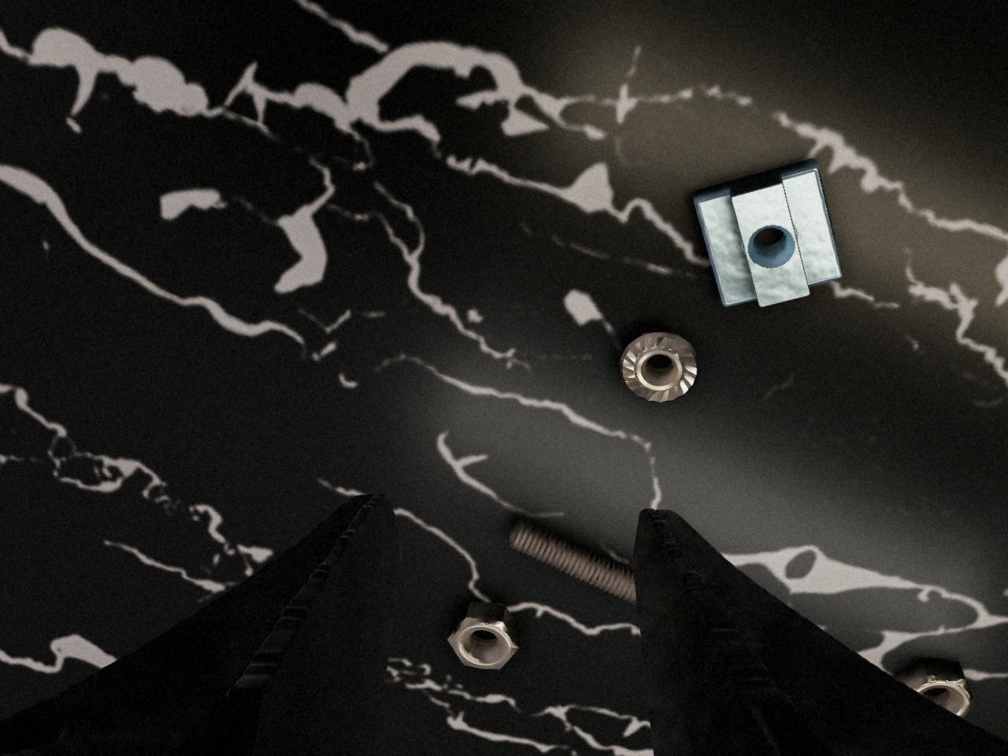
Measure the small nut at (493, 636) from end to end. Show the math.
Physical span ≈ 1.4 cm
Edge pixels: (449, 628), (519, 642)
Apparent span = √((519 − 449)² + (642 − 628)²) = 71 px
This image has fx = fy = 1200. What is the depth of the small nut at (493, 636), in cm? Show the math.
Depth = focal length × physical span ÷ apparent span = 1200 × 1.4 ÷ 71 = 23.7 cm
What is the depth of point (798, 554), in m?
0.224
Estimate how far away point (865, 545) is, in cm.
22.1
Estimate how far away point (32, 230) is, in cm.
21.0
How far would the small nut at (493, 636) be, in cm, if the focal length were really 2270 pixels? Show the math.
Depth = focal length × physical span ÷ apparent span = 2270 × 1.4 ÷ 71 = 44.8 cm
